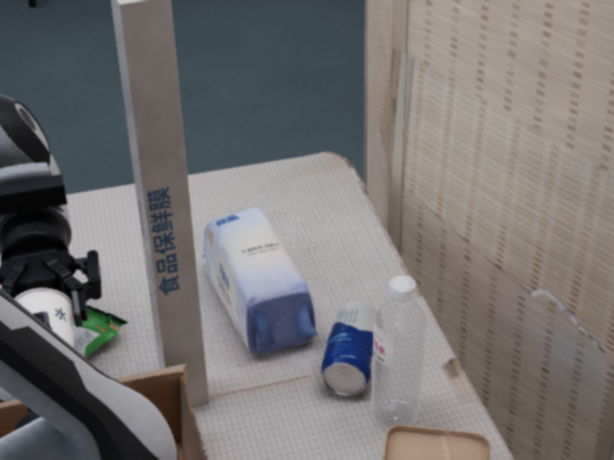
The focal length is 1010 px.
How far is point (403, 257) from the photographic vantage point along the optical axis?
1.841 m

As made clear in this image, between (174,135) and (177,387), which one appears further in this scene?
(177,387)

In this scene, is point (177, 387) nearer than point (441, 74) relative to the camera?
Yes

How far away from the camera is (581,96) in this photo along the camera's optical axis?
4.511 ft

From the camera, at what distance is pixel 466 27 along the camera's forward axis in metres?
1.502

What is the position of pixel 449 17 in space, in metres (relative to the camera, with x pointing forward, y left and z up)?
(1.524, -0.215, 0.321)

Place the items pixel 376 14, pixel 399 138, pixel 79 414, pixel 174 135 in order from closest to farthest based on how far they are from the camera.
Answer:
pixel 79 414
pixel 174 135
pixel 399 138
pixel 376 14

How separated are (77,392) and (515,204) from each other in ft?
3.323

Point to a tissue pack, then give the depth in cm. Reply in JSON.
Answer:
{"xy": [232, 248], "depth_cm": 137.1}

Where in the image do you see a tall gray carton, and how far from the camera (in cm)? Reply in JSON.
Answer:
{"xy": [156, 68], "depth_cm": 99.9}

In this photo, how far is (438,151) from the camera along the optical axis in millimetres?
1655

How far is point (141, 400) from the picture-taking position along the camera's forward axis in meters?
0.735

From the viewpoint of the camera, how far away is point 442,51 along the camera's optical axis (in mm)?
1562

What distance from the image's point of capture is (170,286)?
1150 mm

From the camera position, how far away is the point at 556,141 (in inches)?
56.68

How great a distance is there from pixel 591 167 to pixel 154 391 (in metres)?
0.682

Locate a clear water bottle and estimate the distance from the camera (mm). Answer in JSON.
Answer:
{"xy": [392, 392], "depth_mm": 1192}

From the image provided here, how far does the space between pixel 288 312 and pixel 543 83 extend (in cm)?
48.5

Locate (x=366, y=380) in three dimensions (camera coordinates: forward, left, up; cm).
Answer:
(125.8, -7.4, -18.8)

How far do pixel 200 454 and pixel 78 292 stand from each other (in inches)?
8.51
